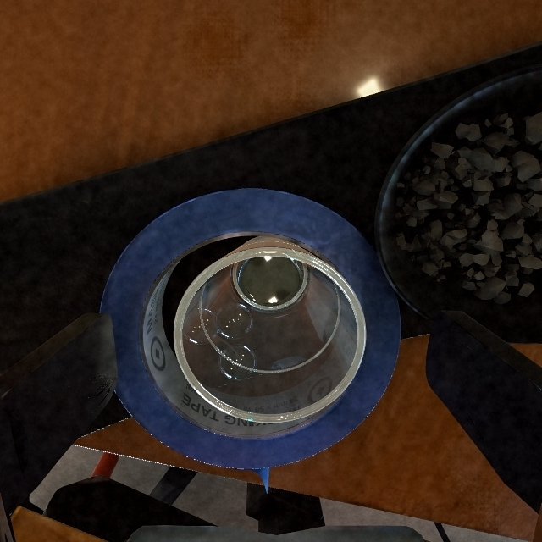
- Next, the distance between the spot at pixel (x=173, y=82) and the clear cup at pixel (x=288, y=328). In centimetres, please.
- 10.5 centimeters
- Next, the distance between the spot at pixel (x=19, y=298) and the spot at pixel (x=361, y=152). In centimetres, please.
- 14.5 centimeters
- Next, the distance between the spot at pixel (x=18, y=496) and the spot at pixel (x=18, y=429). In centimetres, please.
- 1.2 centimeters
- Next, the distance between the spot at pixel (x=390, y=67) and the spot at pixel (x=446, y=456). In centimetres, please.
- 20.4 centimeters
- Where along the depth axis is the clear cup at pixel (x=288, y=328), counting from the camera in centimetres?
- 13.8 centimeters
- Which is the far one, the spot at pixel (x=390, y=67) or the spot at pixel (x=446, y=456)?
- the spot at pixel (x=446, y=456)
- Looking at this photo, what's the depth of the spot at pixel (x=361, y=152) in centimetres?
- 13.8 centimeters
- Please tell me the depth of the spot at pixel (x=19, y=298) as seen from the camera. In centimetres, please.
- 14.2 centimeters
